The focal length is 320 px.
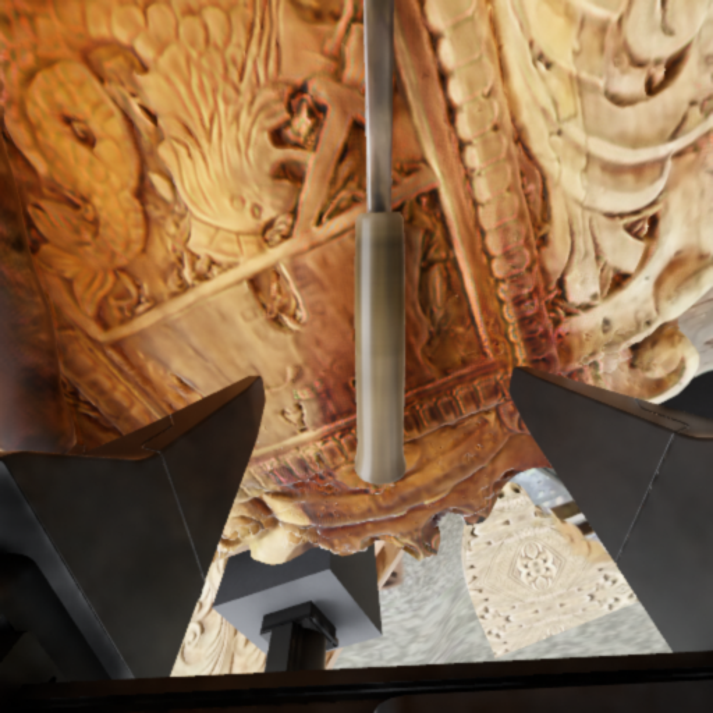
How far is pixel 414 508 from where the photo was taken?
193 millimetres

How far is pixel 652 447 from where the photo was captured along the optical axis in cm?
6.4

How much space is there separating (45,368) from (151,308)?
0.050m

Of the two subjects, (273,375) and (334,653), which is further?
(334,653)

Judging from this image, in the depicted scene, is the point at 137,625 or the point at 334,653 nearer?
the point at 137,625

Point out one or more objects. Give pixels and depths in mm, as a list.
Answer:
- olive-brown handled chisel (375,298): 117 mm

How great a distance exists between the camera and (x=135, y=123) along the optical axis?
0.356ft

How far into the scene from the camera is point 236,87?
0.343ft

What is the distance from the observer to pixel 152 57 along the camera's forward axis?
9.9 cm

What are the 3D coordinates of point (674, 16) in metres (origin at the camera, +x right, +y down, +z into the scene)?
(0.101, -0.108, 0.100)

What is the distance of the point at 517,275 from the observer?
13.4 cm

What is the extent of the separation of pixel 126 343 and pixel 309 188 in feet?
0.345

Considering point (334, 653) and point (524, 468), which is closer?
point (524, 468)

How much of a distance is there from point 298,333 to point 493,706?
12.5cm

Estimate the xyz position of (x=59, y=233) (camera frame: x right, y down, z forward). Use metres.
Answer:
(-0.113, -0.047, 0.120)

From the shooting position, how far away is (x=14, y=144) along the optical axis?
10.9cm

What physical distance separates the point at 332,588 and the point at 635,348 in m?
0.343

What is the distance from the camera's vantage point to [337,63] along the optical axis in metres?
0.104
